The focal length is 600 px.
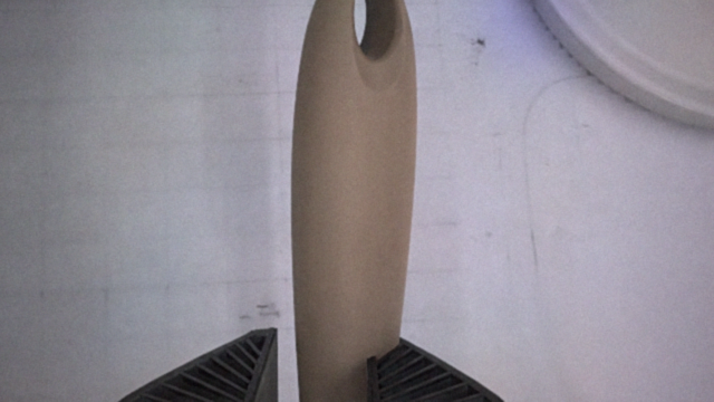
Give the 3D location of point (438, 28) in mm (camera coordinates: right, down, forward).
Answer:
(36, -76, 265)

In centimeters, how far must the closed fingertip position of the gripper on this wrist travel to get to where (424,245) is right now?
12.2

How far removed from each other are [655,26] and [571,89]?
43 mm

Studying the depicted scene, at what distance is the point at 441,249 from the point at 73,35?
178 millimetres

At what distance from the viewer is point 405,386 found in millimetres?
109

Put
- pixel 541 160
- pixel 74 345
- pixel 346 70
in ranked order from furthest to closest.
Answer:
pixel 541 160
pixel 74 345
pixel 346 70

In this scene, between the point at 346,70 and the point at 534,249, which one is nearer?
the point at 346,70

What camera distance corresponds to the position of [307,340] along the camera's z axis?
0.116m

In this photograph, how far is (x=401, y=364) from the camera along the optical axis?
0.385ft

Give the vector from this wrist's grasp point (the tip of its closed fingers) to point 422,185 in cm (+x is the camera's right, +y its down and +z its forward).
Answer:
(2.9, -4.6, 12.0)

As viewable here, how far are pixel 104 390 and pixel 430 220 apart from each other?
145 millimetres

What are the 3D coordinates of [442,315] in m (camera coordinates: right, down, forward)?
(0.035, 0.047, 0.246)

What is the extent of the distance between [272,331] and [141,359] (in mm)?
130

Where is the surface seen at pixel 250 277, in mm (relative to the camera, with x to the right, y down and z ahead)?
(-43, 31, 243)

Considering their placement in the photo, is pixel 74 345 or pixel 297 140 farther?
pixel 74 345

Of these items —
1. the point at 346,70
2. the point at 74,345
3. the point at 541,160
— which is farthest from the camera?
the point at 541,160

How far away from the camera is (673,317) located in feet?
0.827

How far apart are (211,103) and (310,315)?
0.528ft

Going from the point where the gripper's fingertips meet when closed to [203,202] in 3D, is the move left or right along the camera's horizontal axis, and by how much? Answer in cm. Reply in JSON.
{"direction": "left", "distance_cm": 6.1}

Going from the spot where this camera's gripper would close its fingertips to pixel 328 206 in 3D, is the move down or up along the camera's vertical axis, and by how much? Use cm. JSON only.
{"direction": "up", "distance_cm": 3.9}

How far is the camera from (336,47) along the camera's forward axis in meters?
0.101

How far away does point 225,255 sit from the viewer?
0.244 metres

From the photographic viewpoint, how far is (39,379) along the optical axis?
0.763ft

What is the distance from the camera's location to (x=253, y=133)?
252mm

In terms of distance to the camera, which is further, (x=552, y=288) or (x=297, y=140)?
(x=552, y=288)

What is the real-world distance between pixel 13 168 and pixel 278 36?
120mm

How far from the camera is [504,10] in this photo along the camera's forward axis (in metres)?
0.268
